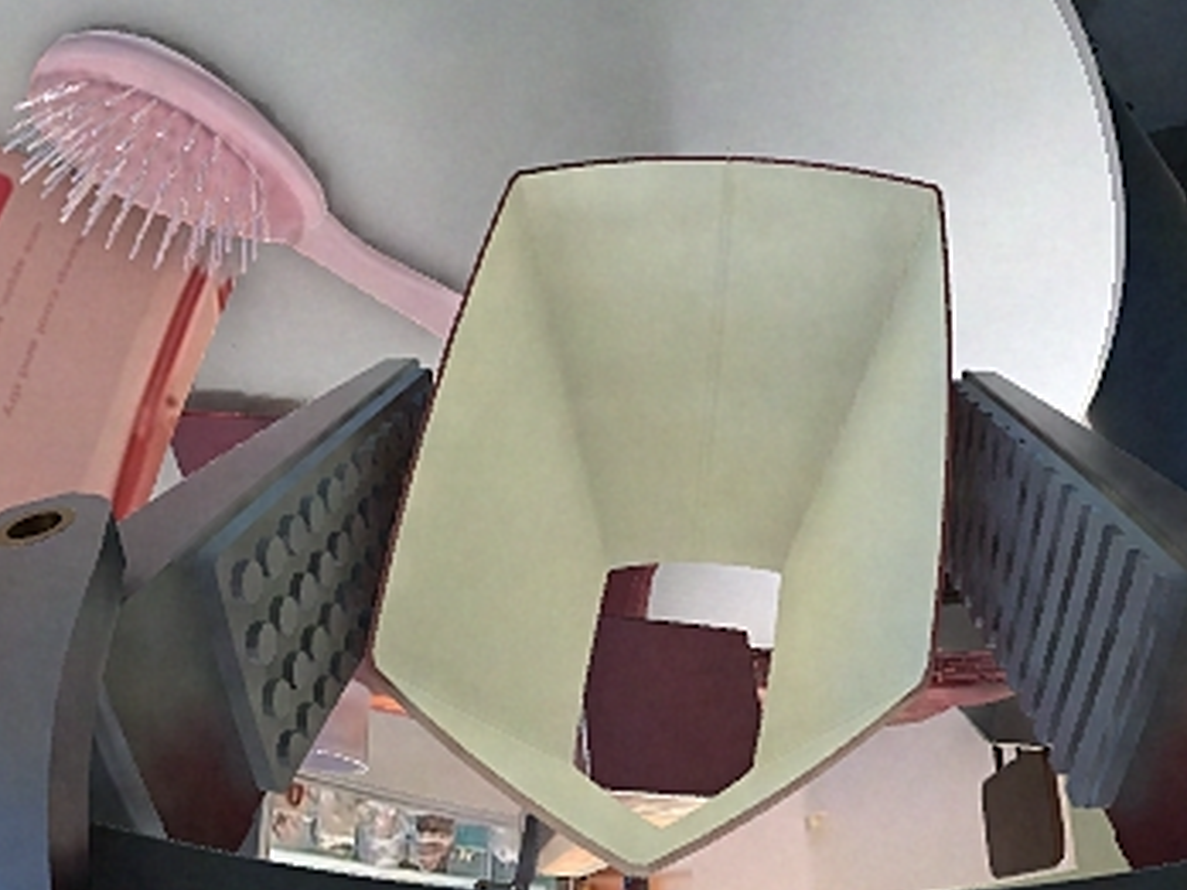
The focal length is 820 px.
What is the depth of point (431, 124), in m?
0.19
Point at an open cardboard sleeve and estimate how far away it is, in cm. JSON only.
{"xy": [629, 369], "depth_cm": 13.2}
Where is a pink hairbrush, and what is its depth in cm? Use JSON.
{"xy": [168, 141], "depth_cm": 16.7}
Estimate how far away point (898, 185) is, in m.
0.09
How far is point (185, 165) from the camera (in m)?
0.17
